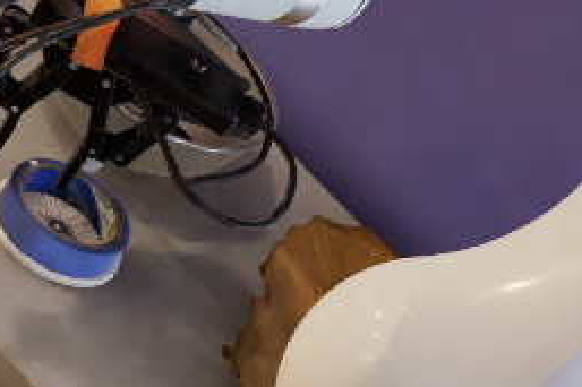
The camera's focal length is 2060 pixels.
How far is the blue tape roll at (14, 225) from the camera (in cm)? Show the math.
Actual size ≈ 9.1 cm
Opposite edges: (7, 182), (117, 255)
Apparent size = √((117 - 7)² + (255 - 182)²) = 132 px
Distance = focal length × actual size / apparent size = 2060 × 9.1 / 132 = 142.0 cm
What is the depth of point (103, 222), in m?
1.471
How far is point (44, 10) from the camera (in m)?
1.244
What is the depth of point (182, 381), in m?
1.420
